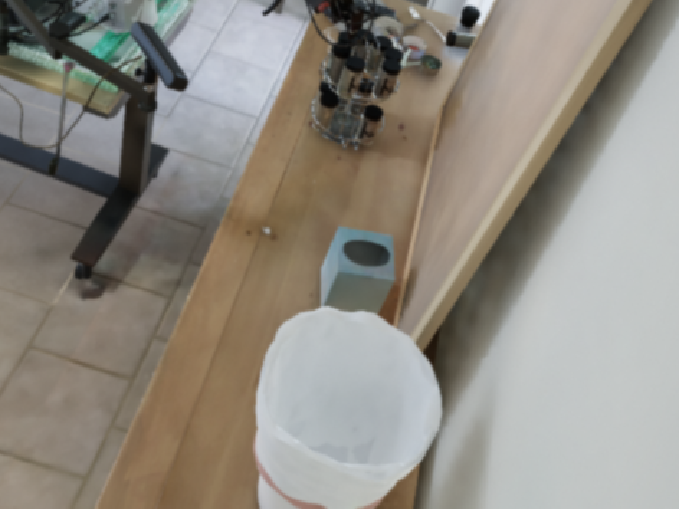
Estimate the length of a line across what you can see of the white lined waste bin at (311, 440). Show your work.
True size: about 25.8 cm
Edge pixels: (256, 407), (441, 407)
Size in the image = 441 - 256 = 185 px
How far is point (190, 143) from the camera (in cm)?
321.2
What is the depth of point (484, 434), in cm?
125.7
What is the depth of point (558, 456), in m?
0.92
